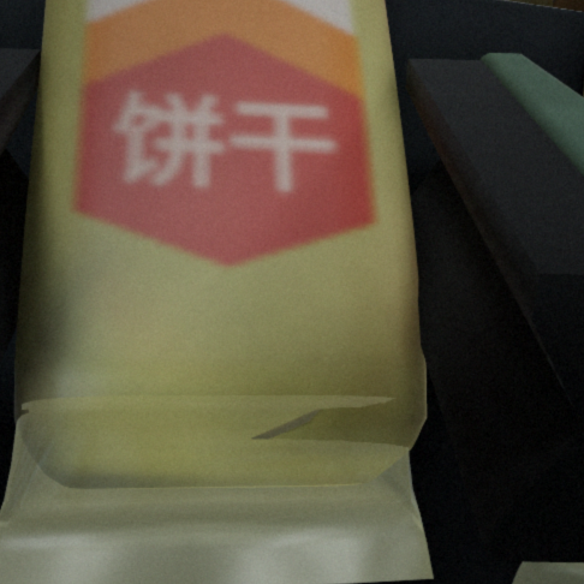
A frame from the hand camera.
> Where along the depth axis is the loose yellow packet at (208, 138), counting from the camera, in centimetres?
9.0 centimetres
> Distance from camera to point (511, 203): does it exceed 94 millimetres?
No
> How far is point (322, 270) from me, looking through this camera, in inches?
3.4 inches
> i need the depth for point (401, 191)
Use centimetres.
9.3 centimetres
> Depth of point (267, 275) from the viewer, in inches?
3.4 inches
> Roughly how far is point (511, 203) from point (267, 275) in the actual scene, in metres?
0.029 metres
